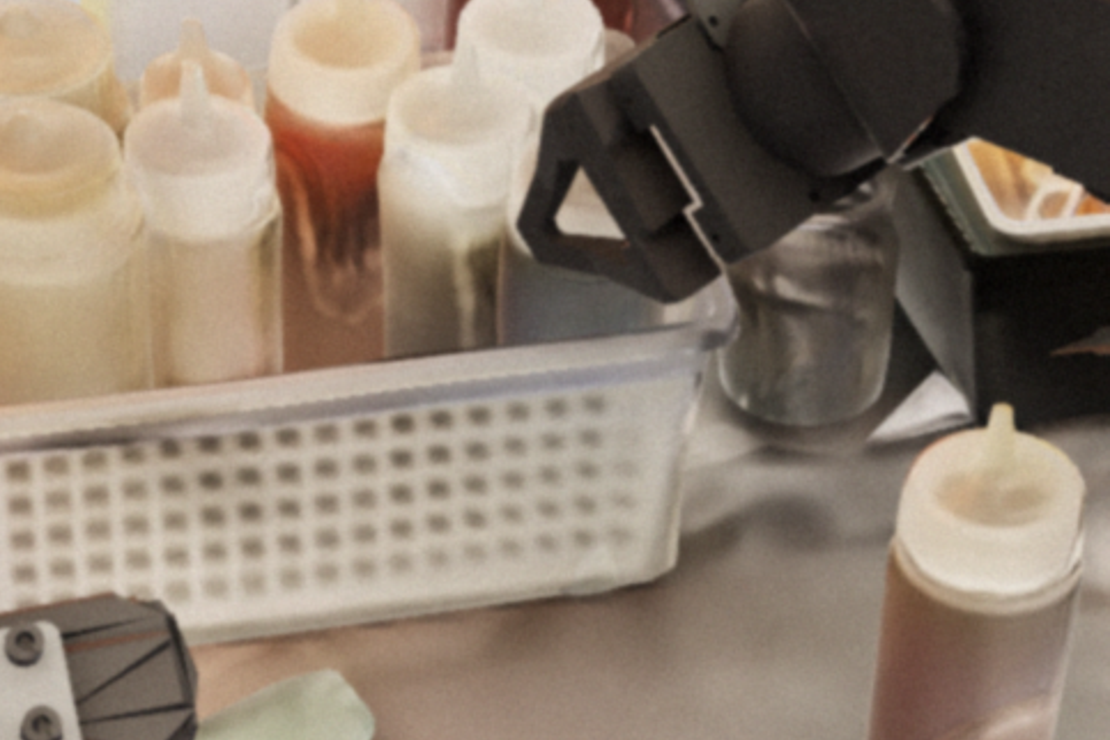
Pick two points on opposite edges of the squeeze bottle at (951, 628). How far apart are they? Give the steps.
Physical span ≈ 5.3 cm
Opposite edges: (880, 619), (1070, 645)
Apparent span = √((1070 − 880)² + (645 − 619)²) = 192 px
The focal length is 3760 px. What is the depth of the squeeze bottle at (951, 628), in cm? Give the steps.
Depth = focal length × physical span / apparent span = 3760 × 5.3 / 192 = 103.8 cm
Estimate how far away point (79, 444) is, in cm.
114.2
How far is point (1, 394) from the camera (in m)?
1.146
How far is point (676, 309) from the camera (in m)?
1.203
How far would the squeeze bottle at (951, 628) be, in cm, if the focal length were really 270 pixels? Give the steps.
Depth = focal length × physical span / apparent span = 270 × 5.3 / 192 = 7.5 cm
